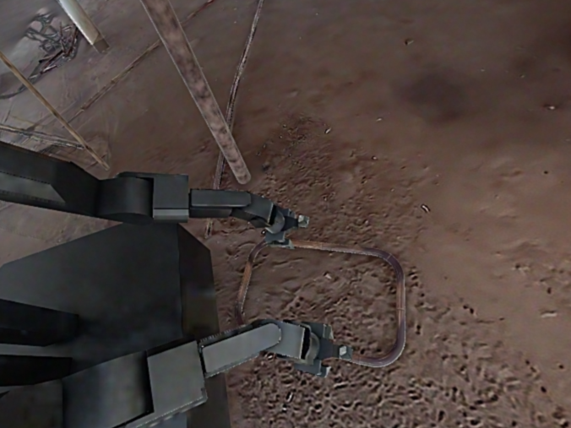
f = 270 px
- How far away does the post @ <216, 121> sit from the point where this was shot? In cm, please.
- about 82.2 cm
- At what distance from the camera does point <8, 385> appear? In cm, please.
- about 48.4 cm
- What distance is point <165, 35> from the camera at? In cm, please.
- about 60.5 cm
- i need the depth for point <93, 425>
In cm, please.
- about 38.1 cm
- Looking at this photo, what's the depth of point <108, 203>? In cm, please.
- about 58.3 cm
